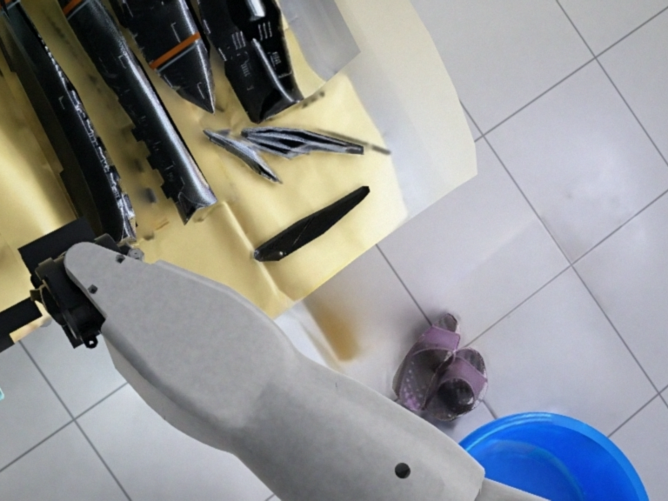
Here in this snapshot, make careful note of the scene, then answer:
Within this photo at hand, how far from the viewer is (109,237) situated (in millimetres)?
614

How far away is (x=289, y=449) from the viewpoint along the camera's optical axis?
544 millimetres

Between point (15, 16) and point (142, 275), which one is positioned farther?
point (15, 16)

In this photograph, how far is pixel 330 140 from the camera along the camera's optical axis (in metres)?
0.996

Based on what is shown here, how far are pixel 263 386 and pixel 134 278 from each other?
0.121 metres

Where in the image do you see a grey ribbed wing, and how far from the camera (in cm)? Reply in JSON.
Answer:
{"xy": [291, 141], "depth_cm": 97.8}

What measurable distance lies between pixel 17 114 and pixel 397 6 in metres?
0.498

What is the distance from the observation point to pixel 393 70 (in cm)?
105.2

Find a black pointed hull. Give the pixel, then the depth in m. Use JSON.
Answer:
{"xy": [189, 71], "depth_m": 0.912}

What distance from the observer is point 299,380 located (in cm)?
56.4

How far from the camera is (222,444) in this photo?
0.578 m

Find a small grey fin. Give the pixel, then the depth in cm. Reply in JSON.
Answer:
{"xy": [231, 148], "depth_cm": 95.1}

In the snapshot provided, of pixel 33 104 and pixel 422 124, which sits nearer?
pixel 33 104

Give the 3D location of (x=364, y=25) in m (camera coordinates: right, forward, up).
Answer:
(0.038, 1.038, 0.285)

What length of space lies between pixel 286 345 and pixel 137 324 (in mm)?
105

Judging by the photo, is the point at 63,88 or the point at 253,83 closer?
the point at 63,88

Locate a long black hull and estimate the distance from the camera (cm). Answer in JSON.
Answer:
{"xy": [83, 158], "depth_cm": 86.8}

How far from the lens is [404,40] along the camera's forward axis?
3.504 feet

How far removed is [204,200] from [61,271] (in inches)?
12.86

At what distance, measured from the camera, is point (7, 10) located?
2.807ft

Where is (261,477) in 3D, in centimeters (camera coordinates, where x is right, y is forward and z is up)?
(-5.1, 56.8, -15.8)
